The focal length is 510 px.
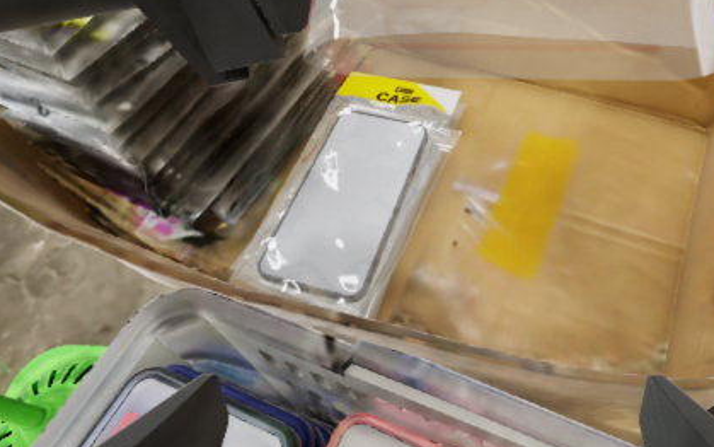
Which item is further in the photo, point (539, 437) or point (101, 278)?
point (101, 278)

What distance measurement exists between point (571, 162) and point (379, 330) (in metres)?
0.29

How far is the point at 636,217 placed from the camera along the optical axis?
36.1 cm

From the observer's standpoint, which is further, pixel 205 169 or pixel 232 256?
pixel 232 256

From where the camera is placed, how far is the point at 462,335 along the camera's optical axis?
0.34m

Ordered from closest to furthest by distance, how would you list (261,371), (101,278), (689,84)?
(261,371), (689,84), (101,278)

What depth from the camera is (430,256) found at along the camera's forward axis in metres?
0.38

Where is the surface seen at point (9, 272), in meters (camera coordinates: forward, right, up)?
(1.336, -0.750, -0.098)

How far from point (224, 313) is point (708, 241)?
0.30 metres

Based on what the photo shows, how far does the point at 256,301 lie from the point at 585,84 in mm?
364

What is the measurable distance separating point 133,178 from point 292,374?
15.5cm

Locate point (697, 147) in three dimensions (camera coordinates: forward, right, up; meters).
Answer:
(0.382, 0.294, 0.064)

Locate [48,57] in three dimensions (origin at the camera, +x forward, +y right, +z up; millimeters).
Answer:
(258, -135, 77)

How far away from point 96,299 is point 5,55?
1085 mm

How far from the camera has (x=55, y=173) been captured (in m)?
0.42

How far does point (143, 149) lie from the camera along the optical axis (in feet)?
1.03

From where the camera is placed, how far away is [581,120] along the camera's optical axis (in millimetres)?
419

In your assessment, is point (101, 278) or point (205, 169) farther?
point (101, 278)

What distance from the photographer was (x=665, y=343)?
1.021ft

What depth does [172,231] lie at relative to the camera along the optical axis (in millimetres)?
411

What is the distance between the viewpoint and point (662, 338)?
1.029 ft

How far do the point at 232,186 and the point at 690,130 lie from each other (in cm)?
38.5

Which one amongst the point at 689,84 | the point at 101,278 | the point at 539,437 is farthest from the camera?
the point at 101,278
